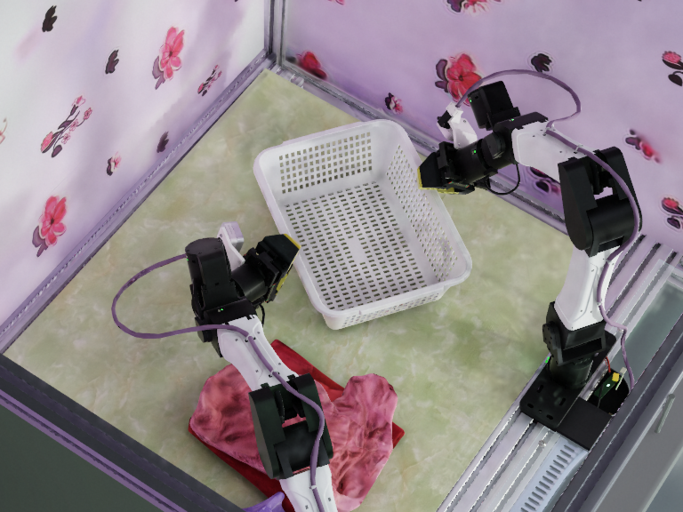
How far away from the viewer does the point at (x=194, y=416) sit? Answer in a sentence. It's roughly 2.6 m from the lens.
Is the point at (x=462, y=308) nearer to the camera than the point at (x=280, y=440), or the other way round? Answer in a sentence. The point at (x=280, y=440) is nearer the lens.
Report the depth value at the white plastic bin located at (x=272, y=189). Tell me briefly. Estimated at 2.9 m.
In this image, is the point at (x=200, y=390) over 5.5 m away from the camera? no
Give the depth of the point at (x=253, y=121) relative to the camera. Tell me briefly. Approximately 3.0 m.
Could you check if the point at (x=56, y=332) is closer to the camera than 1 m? no
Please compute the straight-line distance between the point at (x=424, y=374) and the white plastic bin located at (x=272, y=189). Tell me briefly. About 0.4 m.
